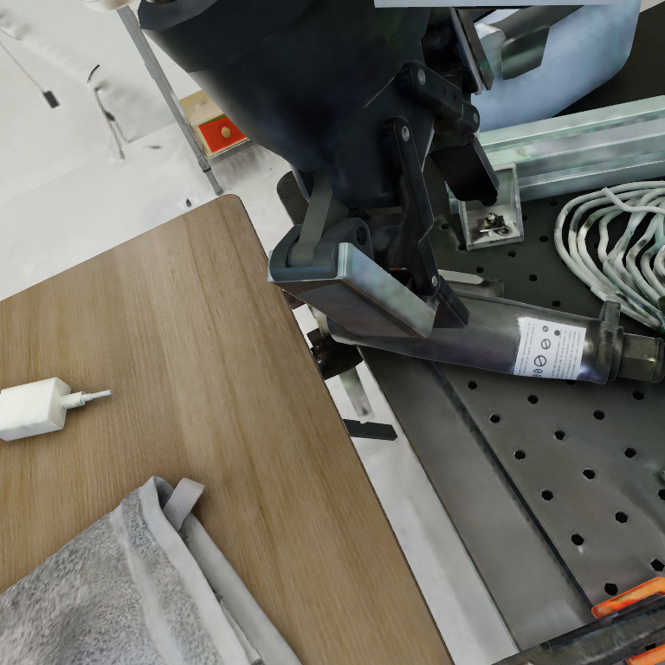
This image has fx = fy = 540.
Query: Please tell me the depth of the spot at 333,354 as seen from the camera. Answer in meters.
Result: 0.450 meters
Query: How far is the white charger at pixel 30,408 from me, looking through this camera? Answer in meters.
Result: 0.407 meters
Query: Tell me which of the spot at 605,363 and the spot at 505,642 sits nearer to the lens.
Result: The spot at 605,363
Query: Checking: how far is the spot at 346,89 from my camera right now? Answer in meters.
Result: 0.147 meters
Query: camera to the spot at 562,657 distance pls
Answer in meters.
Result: 0.225 meters
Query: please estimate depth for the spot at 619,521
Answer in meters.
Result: 0.278 meters
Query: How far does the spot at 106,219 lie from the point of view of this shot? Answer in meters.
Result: 1.725 meters
